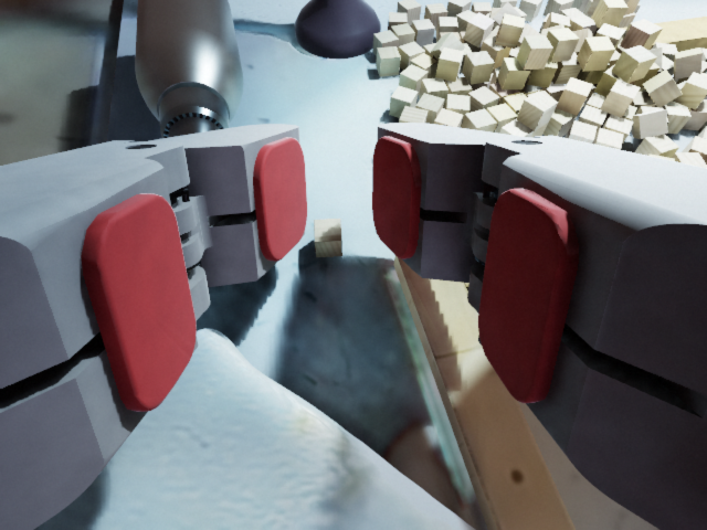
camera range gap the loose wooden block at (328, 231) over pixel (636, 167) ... 8.7 cm
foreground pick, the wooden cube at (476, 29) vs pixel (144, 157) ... pixel (144, 157)
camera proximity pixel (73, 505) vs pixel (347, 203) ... pixel (73, 505)
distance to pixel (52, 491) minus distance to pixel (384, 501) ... -4.3 cm
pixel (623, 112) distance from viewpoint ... 18.3 cm
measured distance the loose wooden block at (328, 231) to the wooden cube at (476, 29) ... 14.0 cm
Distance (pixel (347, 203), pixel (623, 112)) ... 12.7 cm
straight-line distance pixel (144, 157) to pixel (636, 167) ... 7.9 cm
